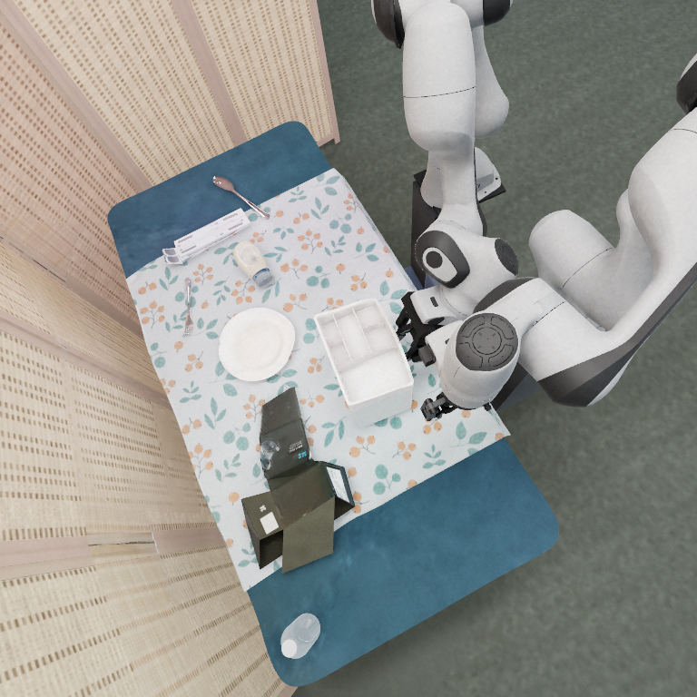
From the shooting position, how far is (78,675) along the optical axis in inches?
29.29

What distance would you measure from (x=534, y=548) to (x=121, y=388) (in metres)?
1.12

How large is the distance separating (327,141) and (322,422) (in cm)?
164.5

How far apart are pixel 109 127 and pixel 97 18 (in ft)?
0.97

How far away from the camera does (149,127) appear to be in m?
1.63

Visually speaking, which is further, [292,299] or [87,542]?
[292,299]

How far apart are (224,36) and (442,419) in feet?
4.92

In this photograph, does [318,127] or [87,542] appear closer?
[87,542]

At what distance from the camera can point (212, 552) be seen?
4.899 feet

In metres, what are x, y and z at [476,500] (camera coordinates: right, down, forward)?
(0.289, 0.342, 1.067)

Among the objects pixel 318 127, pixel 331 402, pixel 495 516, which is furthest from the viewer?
pixel 318 127

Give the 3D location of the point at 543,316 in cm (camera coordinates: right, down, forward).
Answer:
(23.6, -3.9, 57.4)

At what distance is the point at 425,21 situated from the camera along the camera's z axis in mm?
657

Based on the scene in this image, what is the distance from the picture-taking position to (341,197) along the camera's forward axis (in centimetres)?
138.7

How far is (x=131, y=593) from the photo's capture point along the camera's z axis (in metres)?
0.99

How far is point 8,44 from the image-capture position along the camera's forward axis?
1.17m

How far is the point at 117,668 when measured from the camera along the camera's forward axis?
2.718 ft
